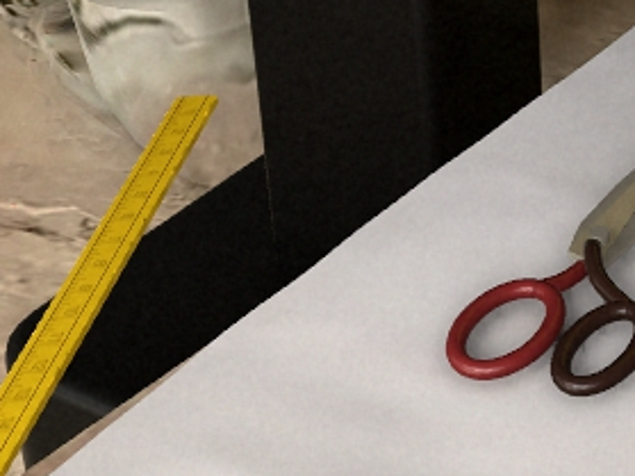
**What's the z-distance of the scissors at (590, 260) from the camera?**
1.17 m

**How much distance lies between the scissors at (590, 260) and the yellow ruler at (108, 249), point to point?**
0.26 m

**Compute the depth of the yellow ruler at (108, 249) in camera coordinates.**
1.26 m

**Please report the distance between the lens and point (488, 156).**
1.29 m

